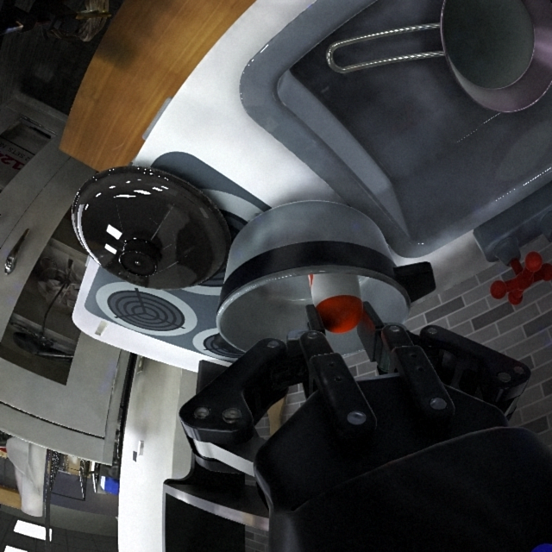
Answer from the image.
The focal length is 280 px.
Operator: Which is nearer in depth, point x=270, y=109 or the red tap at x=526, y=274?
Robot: Point x=270, y=109
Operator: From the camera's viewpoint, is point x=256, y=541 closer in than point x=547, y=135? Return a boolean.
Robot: False
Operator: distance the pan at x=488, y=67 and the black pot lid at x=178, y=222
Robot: Roughly 26.2 cm
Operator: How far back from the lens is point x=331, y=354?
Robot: Roughly 9.9 cm
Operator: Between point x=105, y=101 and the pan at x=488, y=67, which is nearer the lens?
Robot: The pan at x=488, y=67
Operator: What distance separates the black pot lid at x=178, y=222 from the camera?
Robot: Roughly 15.9 cm
